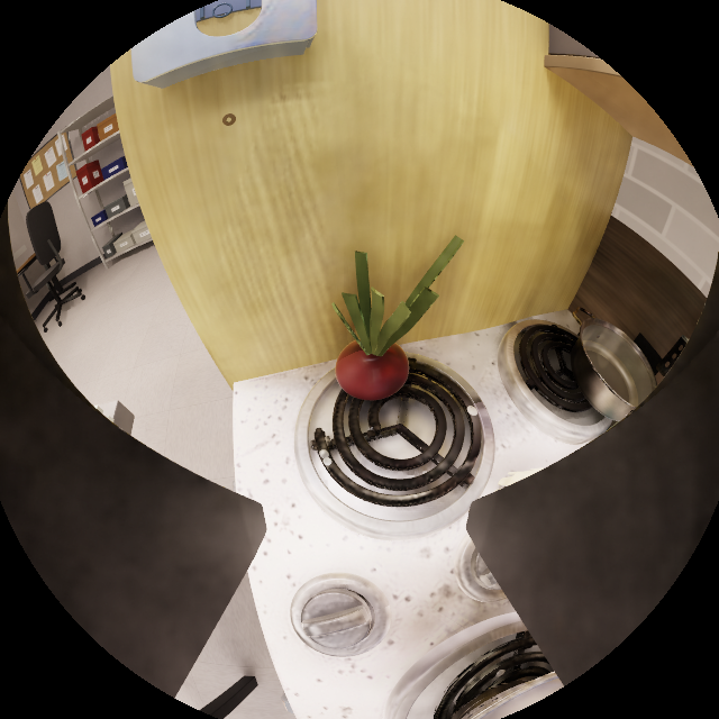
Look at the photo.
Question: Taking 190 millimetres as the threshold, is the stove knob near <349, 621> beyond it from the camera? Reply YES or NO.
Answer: NO

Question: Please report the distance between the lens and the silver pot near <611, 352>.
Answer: approximately 181 millimetres

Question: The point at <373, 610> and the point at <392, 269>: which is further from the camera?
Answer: the point at <392, 269>

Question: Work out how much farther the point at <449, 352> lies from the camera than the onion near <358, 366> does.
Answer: approximately 57 millimetres

